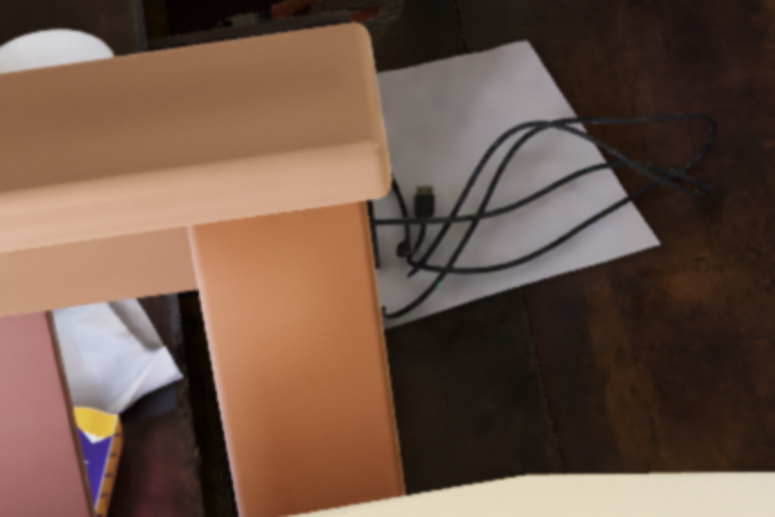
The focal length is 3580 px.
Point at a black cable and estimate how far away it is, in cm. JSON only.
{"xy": [427, 212], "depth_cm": 254.4}
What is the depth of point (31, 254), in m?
1.064
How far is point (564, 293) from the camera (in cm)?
247.9
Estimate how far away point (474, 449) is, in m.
2.374
